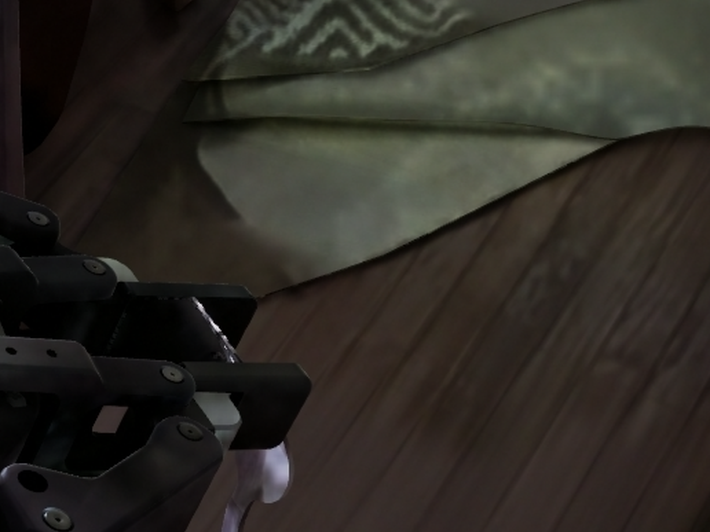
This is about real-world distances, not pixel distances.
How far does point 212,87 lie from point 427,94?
250mm

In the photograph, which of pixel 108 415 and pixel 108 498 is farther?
pixel 108 415

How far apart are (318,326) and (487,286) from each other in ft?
0.622

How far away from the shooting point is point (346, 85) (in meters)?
2.126

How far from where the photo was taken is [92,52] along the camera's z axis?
219.6 centimetres

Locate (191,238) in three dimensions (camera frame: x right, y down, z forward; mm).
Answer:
(-179, -30, 1999)

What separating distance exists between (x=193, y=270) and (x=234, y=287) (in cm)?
154.6

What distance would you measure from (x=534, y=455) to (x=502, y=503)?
0.219 feet

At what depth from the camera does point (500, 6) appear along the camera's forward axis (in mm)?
2206

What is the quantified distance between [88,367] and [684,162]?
70.29 inches

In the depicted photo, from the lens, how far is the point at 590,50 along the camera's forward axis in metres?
2.152

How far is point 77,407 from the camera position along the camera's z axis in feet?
1.212

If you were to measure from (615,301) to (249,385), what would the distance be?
159.0 cm

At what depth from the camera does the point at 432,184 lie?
2055mm

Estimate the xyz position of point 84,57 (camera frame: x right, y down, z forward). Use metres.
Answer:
(-0.325, -0.252, 2.191)

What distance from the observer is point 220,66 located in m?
2.143

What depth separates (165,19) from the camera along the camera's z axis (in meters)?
2.235

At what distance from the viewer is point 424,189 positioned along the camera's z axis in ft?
6.730

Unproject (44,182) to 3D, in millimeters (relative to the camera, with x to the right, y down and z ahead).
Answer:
(-352, -95, 2060)
